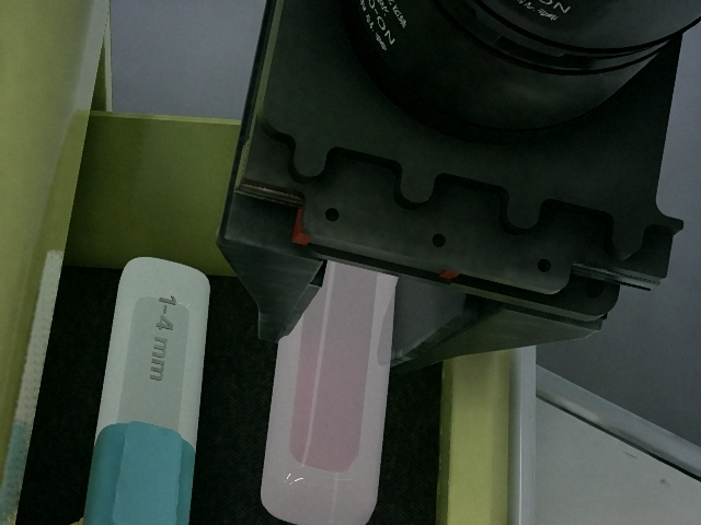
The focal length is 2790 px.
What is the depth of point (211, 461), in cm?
67.8
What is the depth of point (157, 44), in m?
0.905
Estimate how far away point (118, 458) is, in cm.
63.4
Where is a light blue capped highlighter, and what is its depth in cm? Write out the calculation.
Pixel: (145, 372)
Opposite edges: (108, 349), (203, 358)
Span in the image = sqrt((203 - 108)^2 + (358 - 349)^2) = 95 px
Real span: about 2.3 cm
Distance from the camera = focal length * real span / span in the image = 2790 * 2.3 / 95 = 67.5 cm
